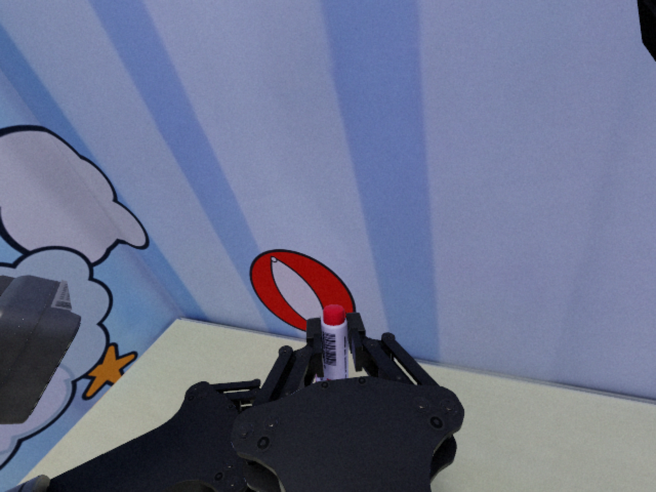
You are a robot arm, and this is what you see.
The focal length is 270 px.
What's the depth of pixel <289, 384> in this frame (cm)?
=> Depth: 12.3 cm.
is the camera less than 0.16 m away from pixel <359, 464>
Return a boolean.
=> true
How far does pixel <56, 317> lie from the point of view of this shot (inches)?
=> Approximately 3.8 in.
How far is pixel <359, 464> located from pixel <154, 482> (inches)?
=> ~5.2 in
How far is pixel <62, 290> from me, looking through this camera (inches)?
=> Looks like 4.4 in.
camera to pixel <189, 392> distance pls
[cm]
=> 20.2 cm from the camera.
